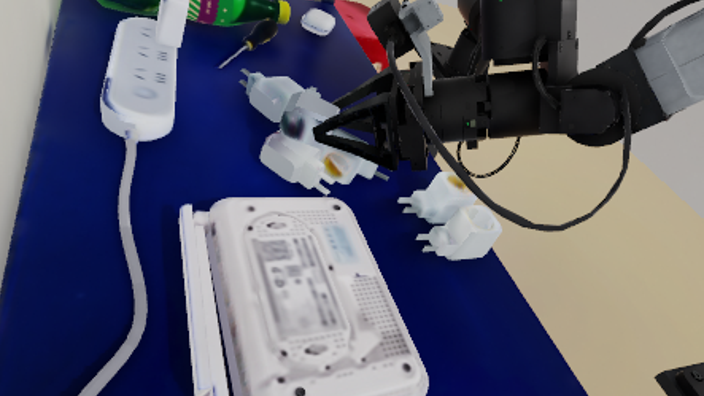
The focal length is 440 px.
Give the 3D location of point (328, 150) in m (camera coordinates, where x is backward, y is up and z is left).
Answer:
(-0.435, 0.046, 0.023)

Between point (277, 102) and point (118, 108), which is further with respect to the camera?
point (277, 102)

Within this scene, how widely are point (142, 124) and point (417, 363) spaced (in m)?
0.298

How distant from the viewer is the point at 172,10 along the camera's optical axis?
46.0 cm

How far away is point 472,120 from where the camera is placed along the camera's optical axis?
0.375m

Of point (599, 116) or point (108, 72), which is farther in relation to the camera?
point (108, 72)

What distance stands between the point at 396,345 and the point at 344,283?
5.6 centimetres

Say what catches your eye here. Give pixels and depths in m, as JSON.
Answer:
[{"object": "white power strip", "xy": [143, 100], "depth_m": 0.400}]

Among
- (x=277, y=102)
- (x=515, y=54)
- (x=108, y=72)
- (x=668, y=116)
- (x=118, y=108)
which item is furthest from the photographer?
(x=277, y=102)

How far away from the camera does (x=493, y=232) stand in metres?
0.398

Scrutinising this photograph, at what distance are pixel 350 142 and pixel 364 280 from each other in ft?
0.474

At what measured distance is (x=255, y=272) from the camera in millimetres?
290

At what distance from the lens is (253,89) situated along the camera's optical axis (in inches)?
19.11

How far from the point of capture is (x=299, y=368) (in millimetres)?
253

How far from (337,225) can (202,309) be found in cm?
12.4

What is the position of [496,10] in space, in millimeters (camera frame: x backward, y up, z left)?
(-351, 147, -114)

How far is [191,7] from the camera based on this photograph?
56.7 cm

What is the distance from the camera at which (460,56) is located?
0.698 m
